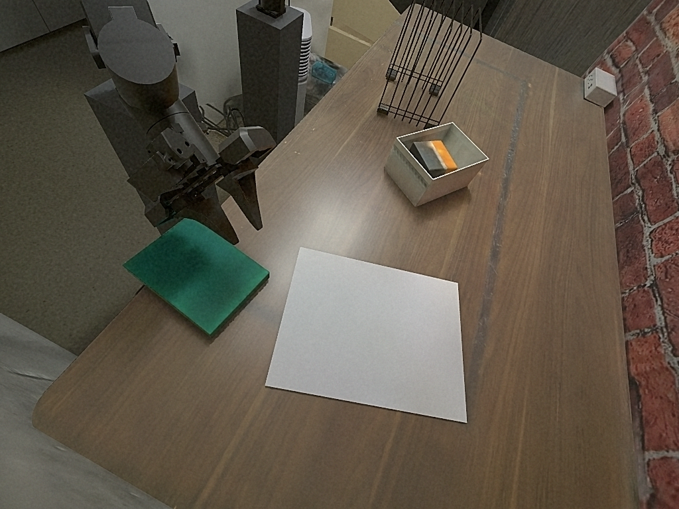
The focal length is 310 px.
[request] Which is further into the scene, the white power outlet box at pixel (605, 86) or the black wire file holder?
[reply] The white power outlet box.
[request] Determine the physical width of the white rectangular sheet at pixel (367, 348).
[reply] 27.9 centimetres.
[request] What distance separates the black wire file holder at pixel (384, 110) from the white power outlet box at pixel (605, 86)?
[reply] 79.1 centimetres.
